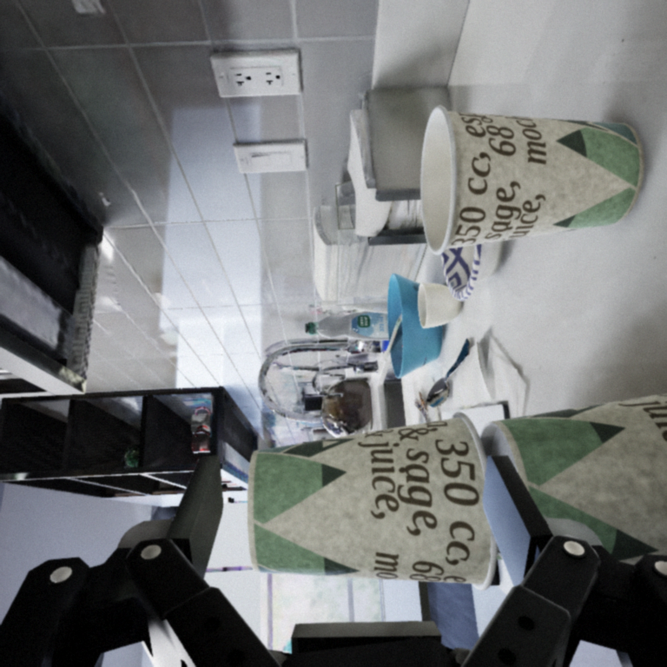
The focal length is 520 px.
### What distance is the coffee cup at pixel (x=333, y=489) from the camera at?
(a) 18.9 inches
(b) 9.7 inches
(b) 9.7 inches

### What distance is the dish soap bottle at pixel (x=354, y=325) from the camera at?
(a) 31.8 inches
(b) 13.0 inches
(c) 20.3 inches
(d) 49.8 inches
(d) 49.8 inches

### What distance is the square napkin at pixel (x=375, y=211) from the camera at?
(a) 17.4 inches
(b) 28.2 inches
(b) 28.2 inches

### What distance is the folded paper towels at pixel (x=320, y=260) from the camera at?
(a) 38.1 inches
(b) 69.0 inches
(a) 38.1 inches

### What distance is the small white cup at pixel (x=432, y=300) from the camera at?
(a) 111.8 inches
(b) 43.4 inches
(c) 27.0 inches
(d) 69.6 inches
(c) 27.0 inches

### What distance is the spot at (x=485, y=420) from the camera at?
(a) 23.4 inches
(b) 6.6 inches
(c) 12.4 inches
(a) 23.4 inches

